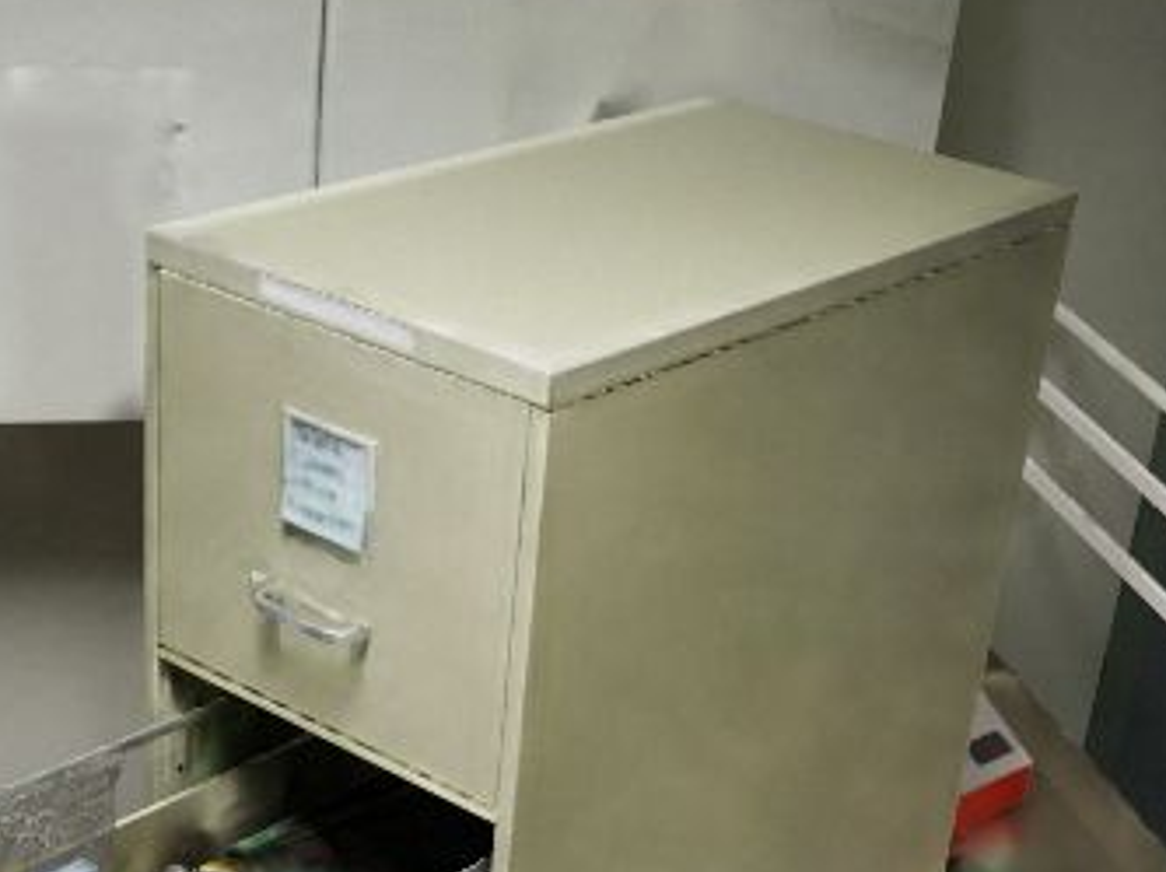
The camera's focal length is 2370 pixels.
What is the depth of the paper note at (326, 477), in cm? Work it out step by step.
Actual size ≈ 7.2 cm
Edges: (319, 535), (332, 438)
Size in pixels = √((332 - 319)² + (535 - 438)²) = 98 px
Distance from the camera = focal length · actual size / size in pixels = 2370 · 7.2 / 98 = 174.1 cm
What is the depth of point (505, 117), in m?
2.177
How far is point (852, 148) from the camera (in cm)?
206.2
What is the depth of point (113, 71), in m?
2.073
